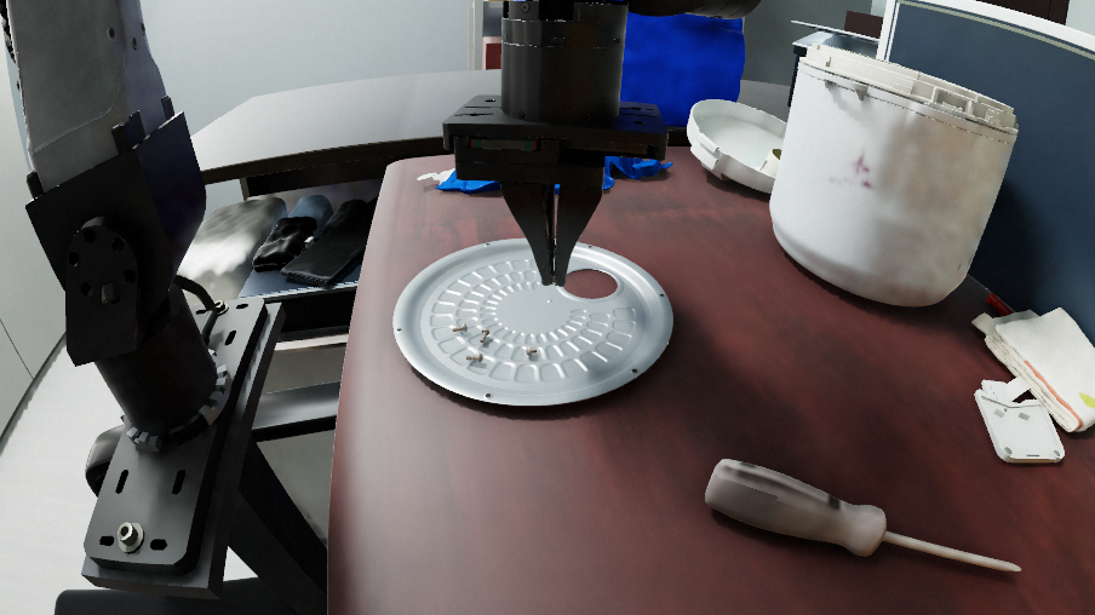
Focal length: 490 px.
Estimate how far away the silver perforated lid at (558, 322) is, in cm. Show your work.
Actual span ≈ 18.4 cm
Endpoints: (393, 322), (673, 322)
Apparent span = 673 - 393 = 280 px
Depth = focal length · actual span / apparent span = 490 · 18.4 / 280 = 32.2 cm
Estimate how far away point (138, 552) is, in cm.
12.0
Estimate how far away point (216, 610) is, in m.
0.340
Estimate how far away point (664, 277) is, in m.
0.383
